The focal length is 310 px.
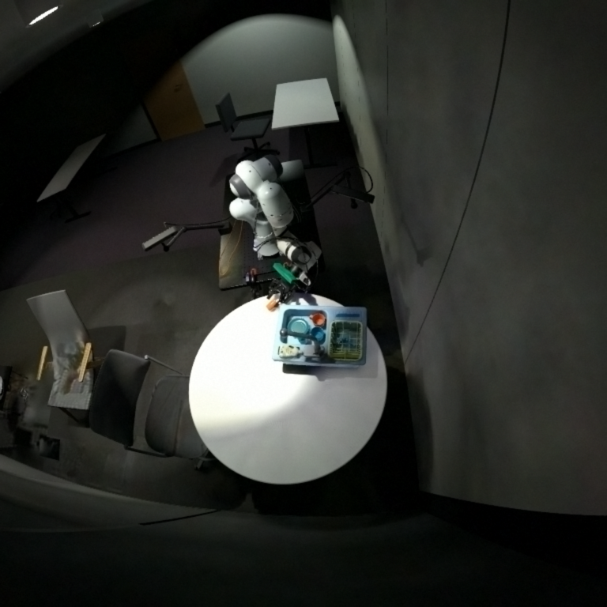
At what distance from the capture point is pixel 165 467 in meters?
2.131

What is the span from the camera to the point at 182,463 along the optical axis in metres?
2.140

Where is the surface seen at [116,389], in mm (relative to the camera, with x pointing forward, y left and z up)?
(1386, 974, -447)

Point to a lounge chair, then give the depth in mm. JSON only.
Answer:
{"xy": [84, 363], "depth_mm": 2074}

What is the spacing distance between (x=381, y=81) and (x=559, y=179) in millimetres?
1787

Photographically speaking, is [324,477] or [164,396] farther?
[324,477]

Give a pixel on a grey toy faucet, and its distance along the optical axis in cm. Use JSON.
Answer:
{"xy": [319, 350], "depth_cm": 123.2}

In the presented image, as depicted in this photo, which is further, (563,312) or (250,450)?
(250,450)

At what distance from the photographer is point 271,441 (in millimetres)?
1200

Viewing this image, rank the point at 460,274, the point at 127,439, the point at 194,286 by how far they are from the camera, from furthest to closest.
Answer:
the point at 194,286 > the point at 127,439 > the point at 460,274

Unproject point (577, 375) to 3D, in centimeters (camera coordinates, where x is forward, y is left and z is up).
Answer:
(45.6, -56.3, -14.7)

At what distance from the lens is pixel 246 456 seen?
3.864 ft

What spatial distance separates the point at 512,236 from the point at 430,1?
0.934m

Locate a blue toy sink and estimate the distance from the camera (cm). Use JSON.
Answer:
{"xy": [285, 312], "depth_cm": 140.6}

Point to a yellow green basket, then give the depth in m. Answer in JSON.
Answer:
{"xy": [337, 355], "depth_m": 1.267}

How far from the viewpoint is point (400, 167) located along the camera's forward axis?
1.751 m

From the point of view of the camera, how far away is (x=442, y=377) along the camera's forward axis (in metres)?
1.391

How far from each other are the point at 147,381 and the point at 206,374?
5.101 ft

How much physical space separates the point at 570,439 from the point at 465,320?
668 millimetres

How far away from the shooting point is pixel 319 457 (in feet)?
3.746

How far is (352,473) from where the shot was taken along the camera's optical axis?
197.4 cm
